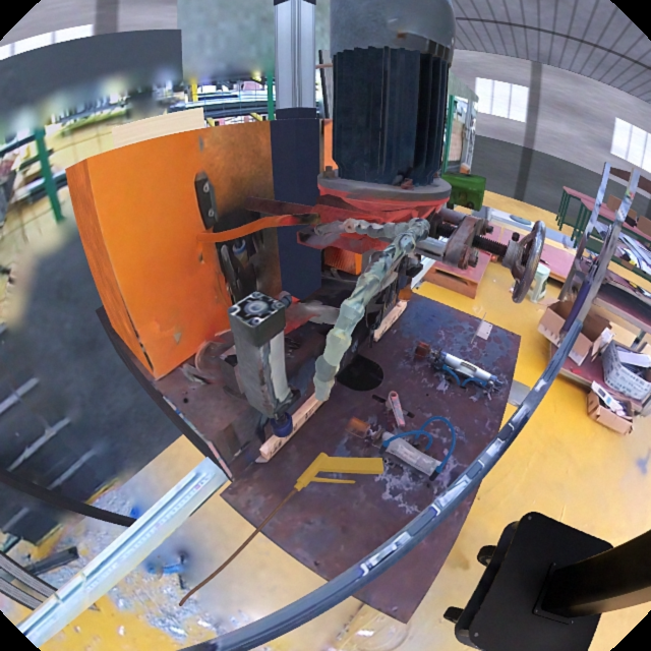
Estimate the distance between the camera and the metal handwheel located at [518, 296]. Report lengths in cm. about 31.0 centimeters
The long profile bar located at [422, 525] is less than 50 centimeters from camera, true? yes
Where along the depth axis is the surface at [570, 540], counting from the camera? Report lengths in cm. about 53.6 centimeters
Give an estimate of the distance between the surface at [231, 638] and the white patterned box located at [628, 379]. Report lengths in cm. about 226.6 centimeters
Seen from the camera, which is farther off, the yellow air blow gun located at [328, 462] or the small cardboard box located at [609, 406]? the small cardboard box
